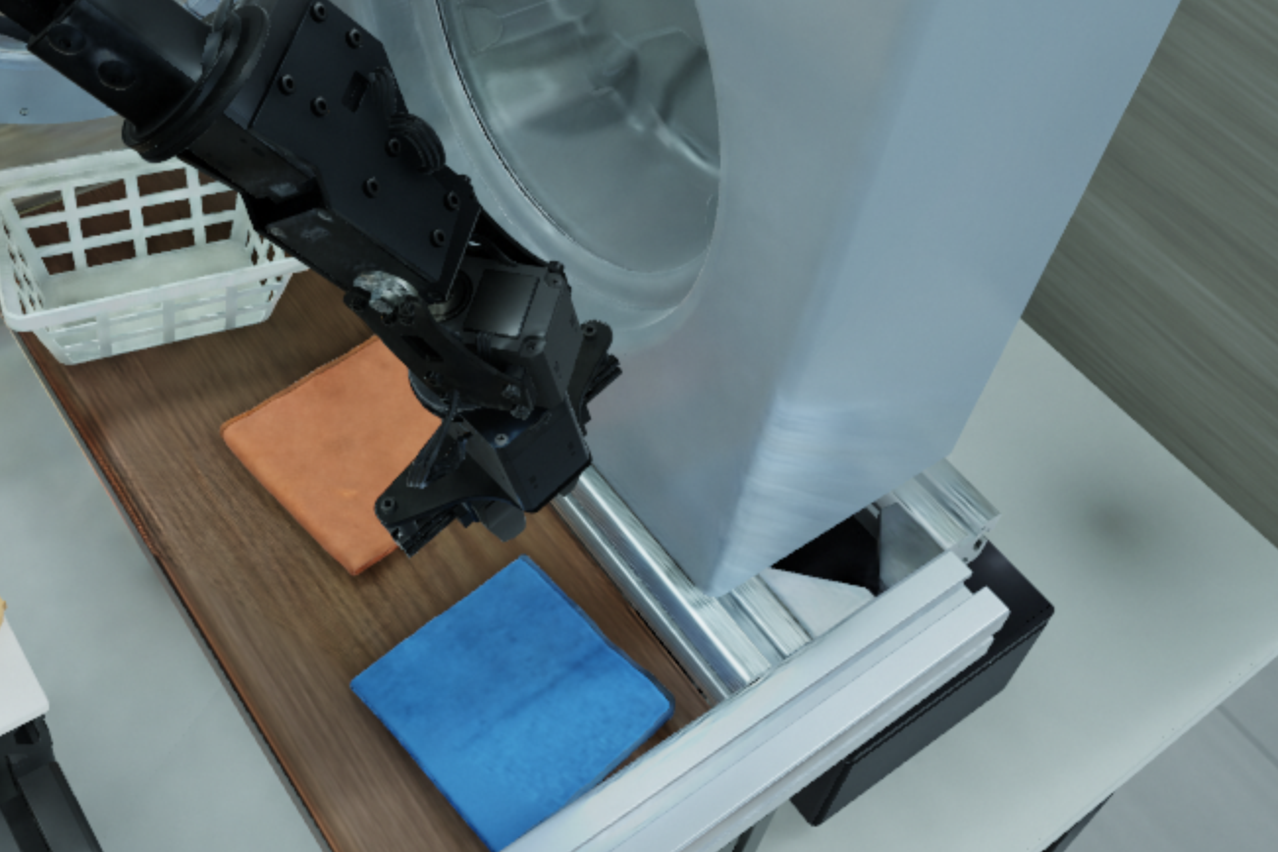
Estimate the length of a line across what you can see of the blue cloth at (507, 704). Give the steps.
Physical size ≈ 10.2 cm
Endpoints: (426, 774), (598, 626)
Size in the image = √((598 − 426)² + (774 − 626)²) = 227 px
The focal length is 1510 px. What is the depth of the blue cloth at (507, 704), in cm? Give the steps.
Distance from the camera = focal length × physical size ÷ size in the image = 1510 × 10.2 ÷ 227 = 67.9 cm
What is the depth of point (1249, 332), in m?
0.83
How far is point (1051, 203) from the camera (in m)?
0.59
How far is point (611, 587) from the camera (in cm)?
70.2
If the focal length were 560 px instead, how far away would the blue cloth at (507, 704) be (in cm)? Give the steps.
Distance from the camera = focal length × physical size ÷ size in the image = 560 × 10.2 ÷ 227 = 25.2 cm
